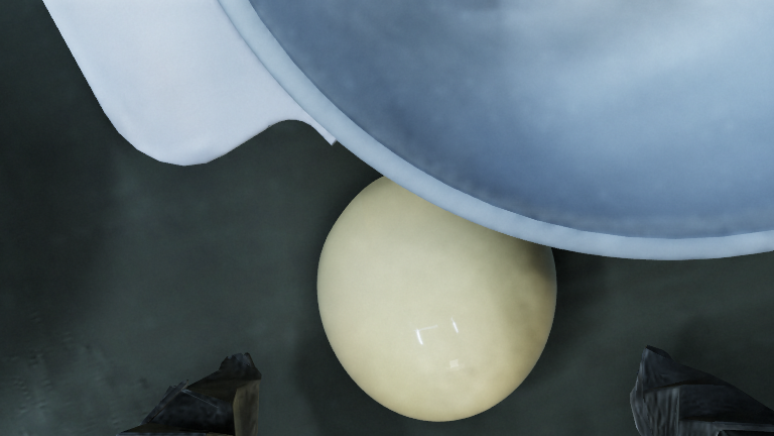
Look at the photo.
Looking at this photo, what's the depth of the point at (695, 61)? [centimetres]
approximately 13.5 cm
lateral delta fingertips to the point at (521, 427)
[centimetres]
1.6 cm to the right
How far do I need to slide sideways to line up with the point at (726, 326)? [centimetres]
5.4 cm to the right
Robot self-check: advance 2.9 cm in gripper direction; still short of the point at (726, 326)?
nope
